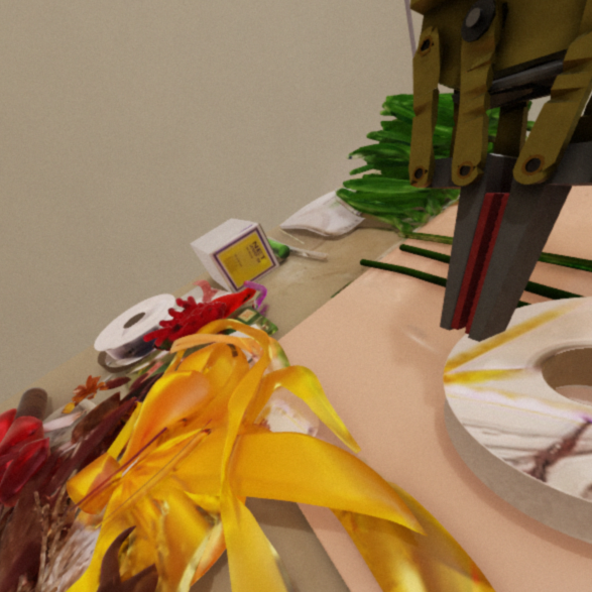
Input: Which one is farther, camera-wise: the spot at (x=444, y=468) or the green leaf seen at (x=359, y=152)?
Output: green leaf seen at (x=359, y=152)
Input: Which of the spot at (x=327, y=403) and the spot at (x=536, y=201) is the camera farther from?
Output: spot at (x=327, y=403)
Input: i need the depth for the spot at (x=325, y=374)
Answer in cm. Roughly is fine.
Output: 22
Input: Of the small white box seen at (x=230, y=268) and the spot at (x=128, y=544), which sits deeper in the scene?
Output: small white box seen at (x=230, y=268)
